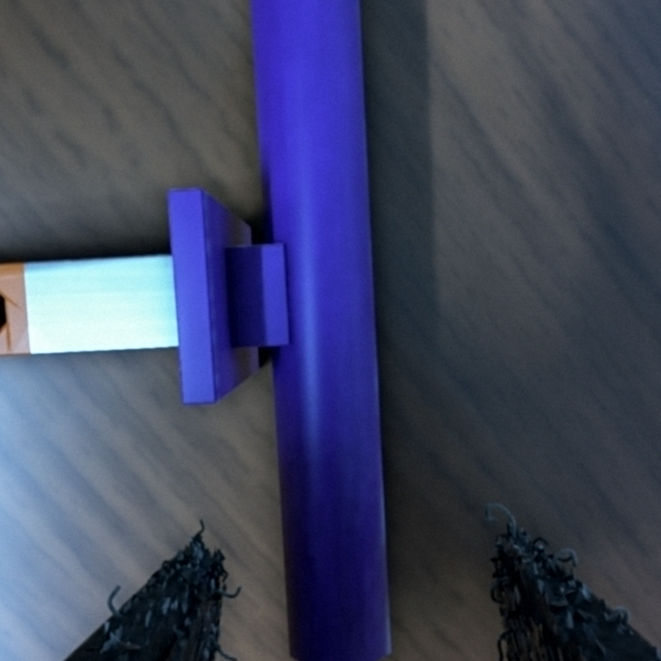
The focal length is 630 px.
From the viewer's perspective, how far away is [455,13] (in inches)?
4.24

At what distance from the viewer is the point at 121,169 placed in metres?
0.101

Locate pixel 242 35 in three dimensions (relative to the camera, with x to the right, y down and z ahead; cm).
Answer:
(-1.4, -4.8, 10.3)

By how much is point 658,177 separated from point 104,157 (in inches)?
3.77

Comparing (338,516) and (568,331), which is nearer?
(338,516)

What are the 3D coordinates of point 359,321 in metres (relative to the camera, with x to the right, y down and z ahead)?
(0.004, -0.001, 0.081)

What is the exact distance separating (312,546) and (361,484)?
0.033 ft

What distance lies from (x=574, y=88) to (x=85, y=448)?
10.3 cm

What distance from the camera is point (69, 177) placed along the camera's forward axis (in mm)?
100

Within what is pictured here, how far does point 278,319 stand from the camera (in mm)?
80

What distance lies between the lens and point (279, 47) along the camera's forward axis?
79mm

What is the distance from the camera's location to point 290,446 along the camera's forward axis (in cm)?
8.2

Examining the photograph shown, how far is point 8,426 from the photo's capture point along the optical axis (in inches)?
3.95

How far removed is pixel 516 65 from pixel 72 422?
96 mm

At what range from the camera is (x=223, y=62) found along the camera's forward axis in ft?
0.337

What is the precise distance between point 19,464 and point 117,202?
4.5 cm

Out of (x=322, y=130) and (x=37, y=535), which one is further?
(x=37, y=535)

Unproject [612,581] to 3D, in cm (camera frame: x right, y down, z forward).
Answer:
(5.2, 4.6, 11.5)

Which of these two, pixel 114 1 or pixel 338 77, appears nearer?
pixel 338 77

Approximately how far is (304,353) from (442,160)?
48 millimetres

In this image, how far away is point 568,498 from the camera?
0.372 feet
